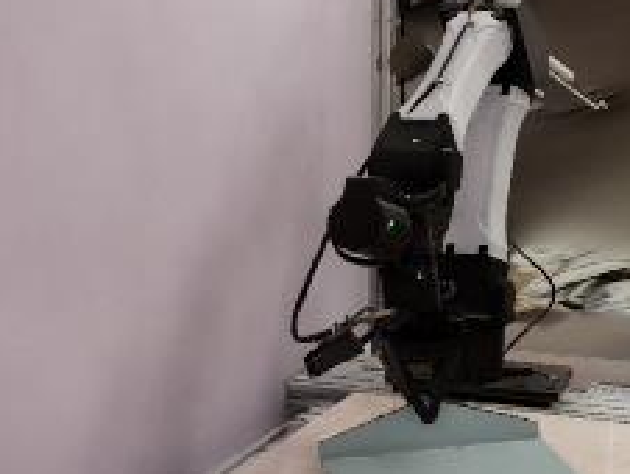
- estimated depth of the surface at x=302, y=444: 113.7 centimeters
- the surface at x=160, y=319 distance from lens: 110.1 centimeters
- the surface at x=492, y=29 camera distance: 122.1 centimeters
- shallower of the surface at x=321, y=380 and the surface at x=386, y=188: the surface at x=386, y=188
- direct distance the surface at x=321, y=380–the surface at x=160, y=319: 32.7 centimeters
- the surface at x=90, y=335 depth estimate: 99.6 centimeters
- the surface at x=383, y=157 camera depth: 112.2 centimeters
